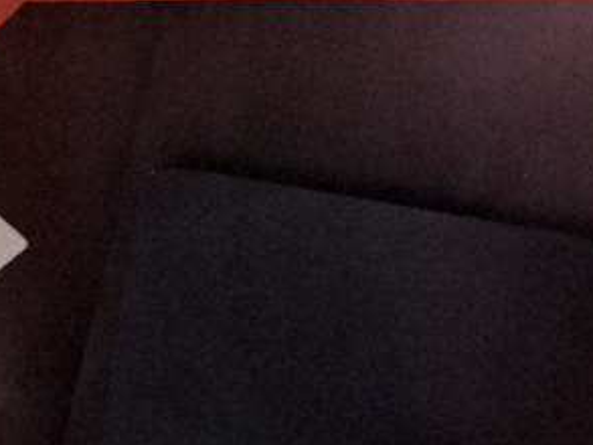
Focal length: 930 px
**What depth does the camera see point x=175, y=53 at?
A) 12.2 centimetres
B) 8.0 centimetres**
B

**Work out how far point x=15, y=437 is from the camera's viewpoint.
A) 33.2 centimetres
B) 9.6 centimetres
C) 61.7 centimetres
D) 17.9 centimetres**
B

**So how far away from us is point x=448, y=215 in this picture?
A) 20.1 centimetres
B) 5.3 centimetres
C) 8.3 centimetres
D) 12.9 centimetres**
C

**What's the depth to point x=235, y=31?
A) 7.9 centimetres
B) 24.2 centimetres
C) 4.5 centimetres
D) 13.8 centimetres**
A

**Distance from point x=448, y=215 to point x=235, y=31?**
2.5 centimetres

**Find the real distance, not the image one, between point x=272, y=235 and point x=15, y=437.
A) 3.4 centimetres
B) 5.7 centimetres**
A

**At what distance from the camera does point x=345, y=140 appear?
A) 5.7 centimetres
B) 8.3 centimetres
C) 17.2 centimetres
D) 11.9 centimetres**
B

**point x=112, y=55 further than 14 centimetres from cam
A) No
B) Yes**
A

